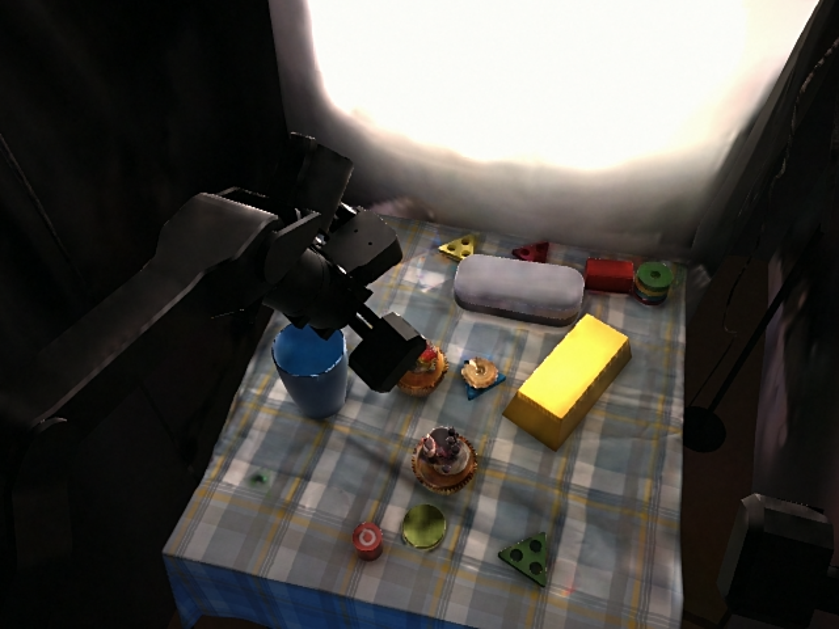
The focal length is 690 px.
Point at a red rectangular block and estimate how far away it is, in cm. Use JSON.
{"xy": [606, 279], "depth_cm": 87.6}
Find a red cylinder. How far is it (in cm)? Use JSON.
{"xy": [372, 540], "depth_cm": 66.6}
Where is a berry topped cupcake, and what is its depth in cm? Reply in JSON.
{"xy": [454, 469], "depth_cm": 68.9}
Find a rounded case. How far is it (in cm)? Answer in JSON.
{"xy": [485, 287], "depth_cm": 85.3}
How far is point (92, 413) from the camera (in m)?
0.371
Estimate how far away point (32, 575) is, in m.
0.334
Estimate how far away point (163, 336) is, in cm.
40.7
